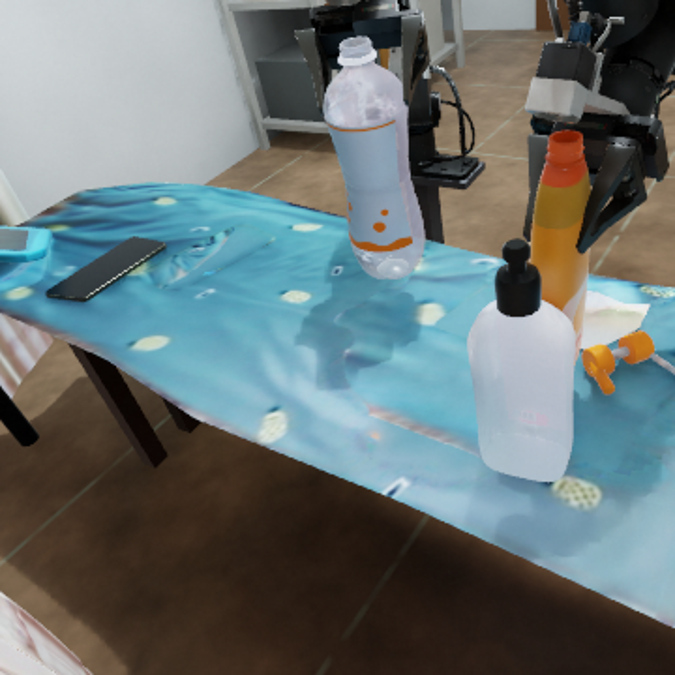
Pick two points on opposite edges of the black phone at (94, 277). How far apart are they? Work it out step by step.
Actual span ~ 17.0 cm
Edge pixels: (61, 299), (154, 240)
Apparent span = sqrt((154 - 61)**2 + (299 - 240)**2) = 110 px
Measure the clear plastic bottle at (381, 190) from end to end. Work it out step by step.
Actual span ~ 26.2 cm
Edge pixels: (350, 37), (400, 277)
Apparent span = sqrt((400 - 350)**2 + (277 - 37)**2) = 245 px
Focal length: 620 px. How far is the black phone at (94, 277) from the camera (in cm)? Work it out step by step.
Depth = focal length * actual span / apparent span = 620 * 17.0 / 110 = 95.8 cm
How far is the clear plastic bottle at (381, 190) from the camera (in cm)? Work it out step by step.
Depth = focal length * actual span / apparent span = 620 * 26.2 / 245 = 66.3 cm
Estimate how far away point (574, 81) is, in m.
0.403
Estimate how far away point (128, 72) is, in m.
1.930
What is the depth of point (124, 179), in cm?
200.1
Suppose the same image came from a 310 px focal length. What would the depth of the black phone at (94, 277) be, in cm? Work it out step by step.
Depth = focal length * actual span / apparent span = 310 * 17.0 / 110 = 47.9 cm
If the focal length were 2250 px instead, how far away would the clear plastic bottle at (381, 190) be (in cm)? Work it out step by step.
Depth = focal length * actual span / apparent span = 2250 * 26.2 / 245 = 240.6 cm
